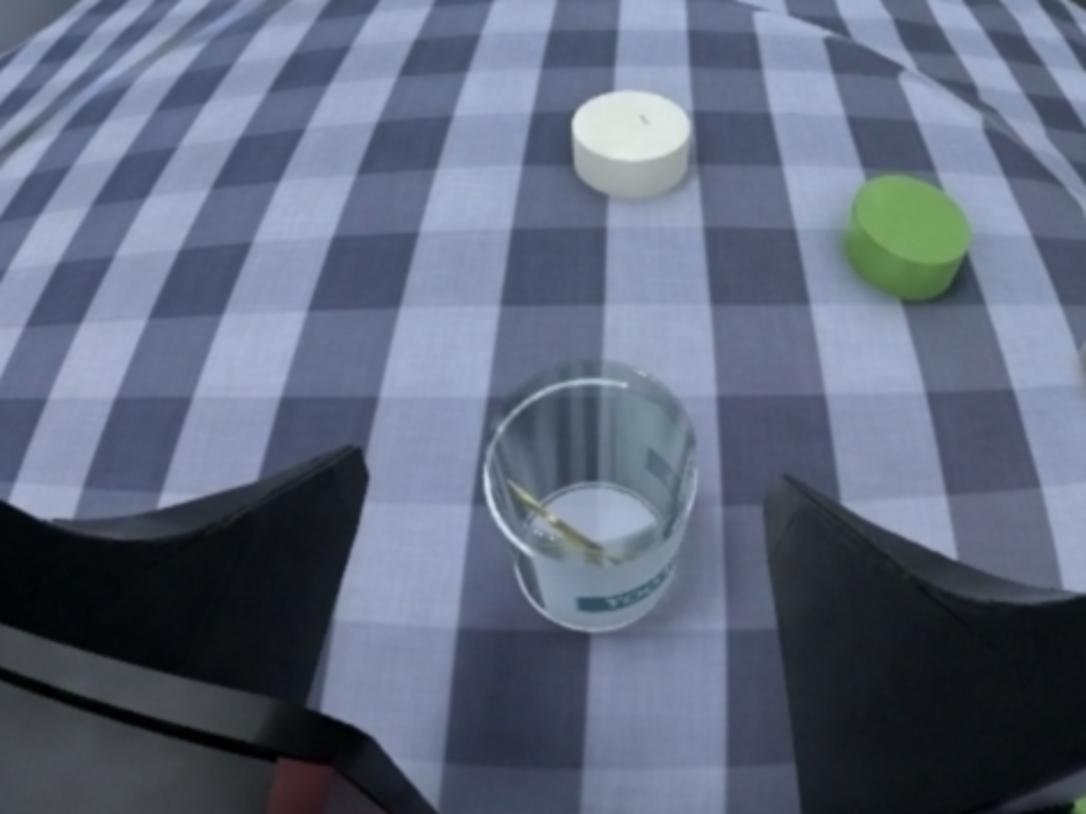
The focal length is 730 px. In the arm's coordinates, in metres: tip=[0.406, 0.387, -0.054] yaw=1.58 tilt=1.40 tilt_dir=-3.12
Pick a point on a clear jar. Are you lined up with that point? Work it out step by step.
Clear jar: at (600, 423)
Where the gripper would land if it went straight down: (573, 532)
Error right in the picture ≈ 0.005 m
Error up in the picture ≈ 0.029 m
Picture right, in the arm's axes = (cos(yaw), sin(yaw)) = (cos(1.58), sin(1.58)) = (-0.009, 1.000)
Picture up, in the arm's axes = (-sin(yaw), cos(yaw)) = (-1.000, -0.009)
Move = error right · picture right + error up · picture up = 0.005 · (-0.009, 1.000) + 0.029 · (-1.000, -0.009) = (-0.029, 0.005) m
Goal = tip + move = (0.406, 0.387) + (-0.029, 0.005) = (0.377, 0.392) m
Length of the move = √((-0.029)² + 0.005²) = 0.029 m
Lined up (within 0.02 m)? 0.029 ≥ 0.02, so no
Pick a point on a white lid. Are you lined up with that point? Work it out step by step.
White lid: at (609, 157)
Where the gripper would land if it went straight down: (573, 532)
Error right in the picture ≈ 0.004 m
Error up in the picture ≈ 0.164 m
Picture right, in the arm's axes = (cos(yaw), sin(yaw)) = (cos(1.58), sin(1.58)) = (-0.009, 1.000)
Picture up, in the arm's axes = (-sin(yaw), cos(yaw)) = (-1.000, -0.009)
Move = error right · picture right + error up · picture up = 0.004 · (-0.009, 1.000) + 0.164 · (-1.000, -0.009) = (-0.164, 0.003) m
Goal = tip + move = (0.406, 0.387) + (-0.164, 0.003) = (0.242, 0.390) m
Length of the move = √((-0.164)² + 0.003²) = 0.164 m
Lined up (within 0.02 m)? 0.164 ≥ 0.02, so no
